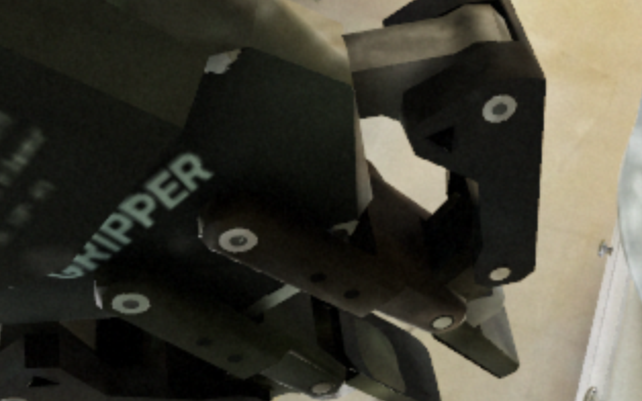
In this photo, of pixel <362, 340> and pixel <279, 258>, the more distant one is pixel <362, 340>.
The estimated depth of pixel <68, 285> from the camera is 5.8 inches.
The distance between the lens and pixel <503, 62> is 4.6 inches.
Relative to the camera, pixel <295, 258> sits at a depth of 5.4 inches.
